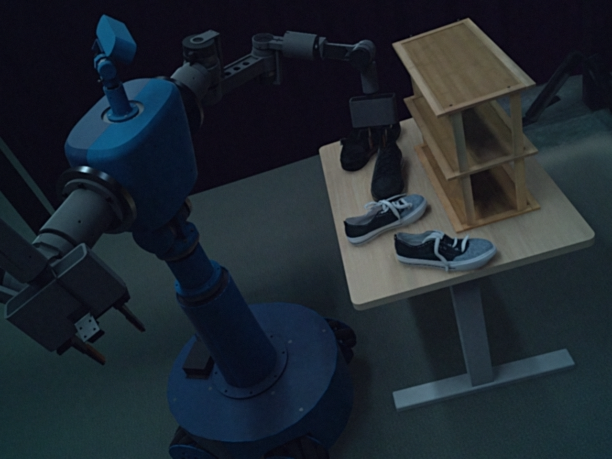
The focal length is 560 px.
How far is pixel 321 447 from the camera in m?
1.629

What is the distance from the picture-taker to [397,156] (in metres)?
1.725

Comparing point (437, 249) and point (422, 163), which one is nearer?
point (437, 249)

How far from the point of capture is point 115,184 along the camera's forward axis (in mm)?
1081

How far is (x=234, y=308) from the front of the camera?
1546 millimetres

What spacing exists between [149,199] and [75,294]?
0.445 metres

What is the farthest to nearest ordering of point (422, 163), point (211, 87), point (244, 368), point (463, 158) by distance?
point (422, 163), point (244, 368), point (211, 87), point (463, 158)

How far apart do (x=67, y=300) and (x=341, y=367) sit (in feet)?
3.644

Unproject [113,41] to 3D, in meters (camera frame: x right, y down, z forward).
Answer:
(-0.358, -0.348, 1.038)

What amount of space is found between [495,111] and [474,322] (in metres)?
0.590

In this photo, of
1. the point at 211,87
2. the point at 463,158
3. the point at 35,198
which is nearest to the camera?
the point at 463,158

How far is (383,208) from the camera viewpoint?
5.097 feet

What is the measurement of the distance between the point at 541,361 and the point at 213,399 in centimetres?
103.2

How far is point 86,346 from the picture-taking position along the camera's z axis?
83.4cm

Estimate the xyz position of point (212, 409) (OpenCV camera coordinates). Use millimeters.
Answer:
(-283, 543, 1691)

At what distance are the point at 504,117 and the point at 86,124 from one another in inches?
41.56

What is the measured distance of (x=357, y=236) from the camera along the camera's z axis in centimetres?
156.7

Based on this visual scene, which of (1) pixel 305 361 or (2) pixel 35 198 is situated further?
(2) pixel 35 198

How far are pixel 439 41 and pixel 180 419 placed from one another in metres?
1.341

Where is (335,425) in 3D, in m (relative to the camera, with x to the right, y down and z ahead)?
(0.089, 0.596, 1.702)

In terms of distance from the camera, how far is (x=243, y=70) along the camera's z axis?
1618 mm

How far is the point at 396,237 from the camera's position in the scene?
1444 millimetres

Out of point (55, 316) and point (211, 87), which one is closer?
point (55, 316)
